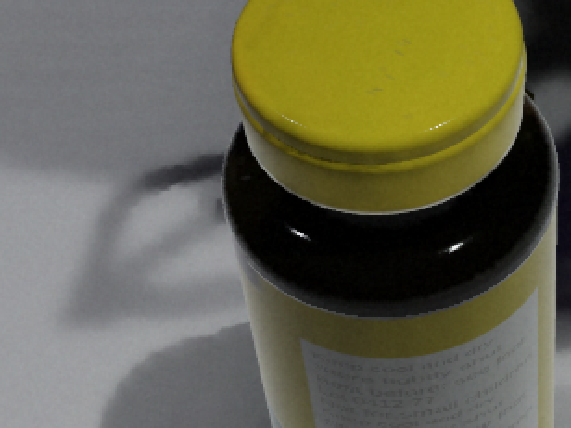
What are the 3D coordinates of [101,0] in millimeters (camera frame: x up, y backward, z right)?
(47, -413, -41)

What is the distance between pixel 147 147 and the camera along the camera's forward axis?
384 millimetres

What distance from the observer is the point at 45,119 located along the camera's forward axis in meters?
0.392

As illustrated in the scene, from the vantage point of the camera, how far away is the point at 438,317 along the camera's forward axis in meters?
0.257

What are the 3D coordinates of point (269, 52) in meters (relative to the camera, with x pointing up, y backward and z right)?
(0.022, -0.246, -0.002)

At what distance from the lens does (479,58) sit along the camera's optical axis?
9.52 inches

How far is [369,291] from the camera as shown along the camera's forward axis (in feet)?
0.829

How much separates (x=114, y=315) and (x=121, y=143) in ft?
0.145

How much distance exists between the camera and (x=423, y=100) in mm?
238

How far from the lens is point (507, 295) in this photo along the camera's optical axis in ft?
0.858

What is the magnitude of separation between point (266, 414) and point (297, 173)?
0.340 ft

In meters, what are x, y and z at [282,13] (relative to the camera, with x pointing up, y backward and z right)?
(0.027, -0.251, 0.000)

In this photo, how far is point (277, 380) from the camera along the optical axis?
28.7 centimetres

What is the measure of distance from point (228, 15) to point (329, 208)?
165mm

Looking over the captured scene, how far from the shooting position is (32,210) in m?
0.376
